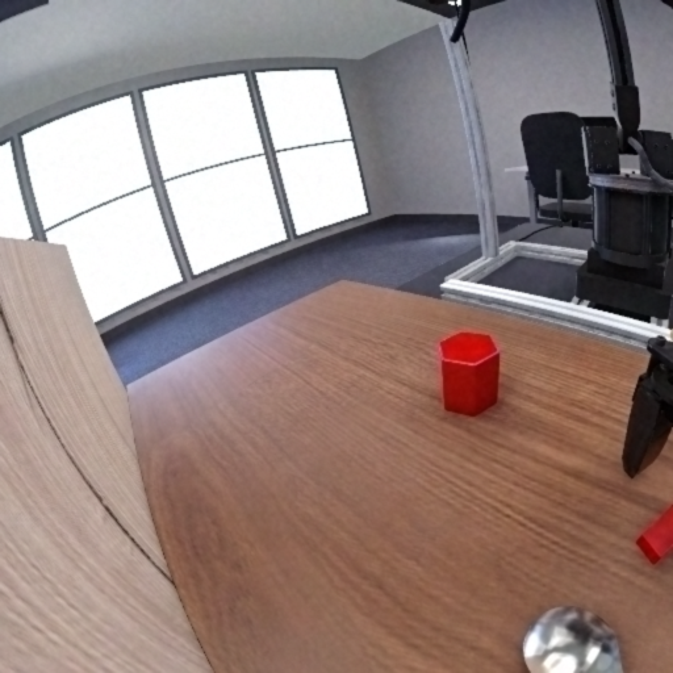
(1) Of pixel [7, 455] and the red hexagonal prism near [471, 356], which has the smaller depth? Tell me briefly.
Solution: That's pixel [7, 455].
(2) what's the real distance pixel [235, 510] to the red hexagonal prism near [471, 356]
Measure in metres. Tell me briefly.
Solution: 0.163 metres or so.
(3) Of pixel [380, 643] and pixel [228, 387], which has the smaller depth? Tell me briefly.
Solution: Looks like pixel [380, 643].
